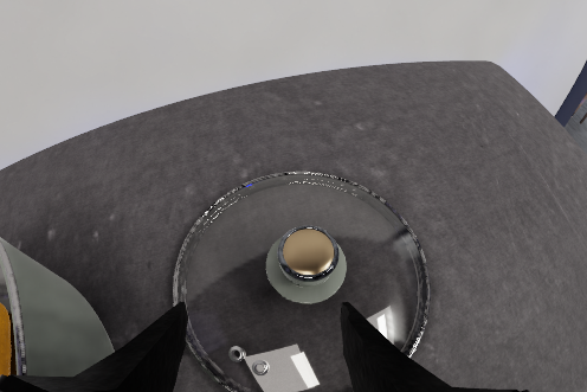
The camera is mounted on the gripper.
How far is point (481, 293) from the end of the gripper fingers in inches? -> about 9.8 inches
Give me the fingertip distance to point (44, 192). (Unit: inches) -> about 15.4 inches
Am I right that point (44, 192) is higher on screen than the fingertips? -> yes
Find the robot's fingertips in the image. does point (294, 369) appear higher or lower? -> lower
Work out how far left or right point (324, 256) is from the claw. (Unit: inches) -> 1.5 inches right
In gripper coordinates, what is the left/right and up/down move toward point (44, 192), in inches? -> 12.8 inches left, then 0.6 inches down
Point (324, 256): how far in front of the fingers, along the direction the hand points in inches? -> about 3.3 inches
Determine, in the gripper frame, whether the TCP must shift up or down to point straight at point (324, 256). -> down
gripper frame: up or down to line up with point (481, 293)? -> down
